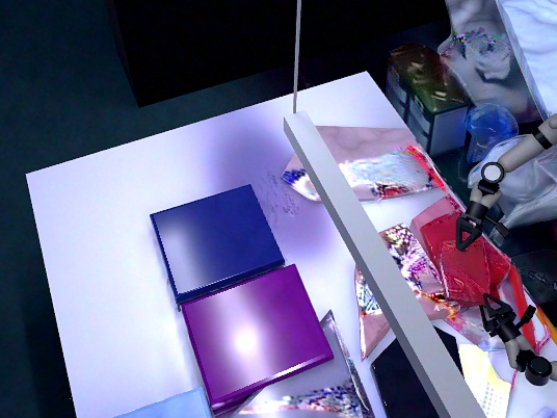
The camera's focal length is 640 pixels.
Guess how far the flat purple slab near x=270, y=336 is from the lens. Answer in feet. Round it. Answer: 6 feet, roughly.
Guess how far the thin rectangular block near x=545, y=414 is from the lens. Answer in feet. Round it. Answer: 6 feet, roughly.
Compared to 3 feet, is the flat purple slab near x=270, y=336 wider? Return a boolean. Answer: false
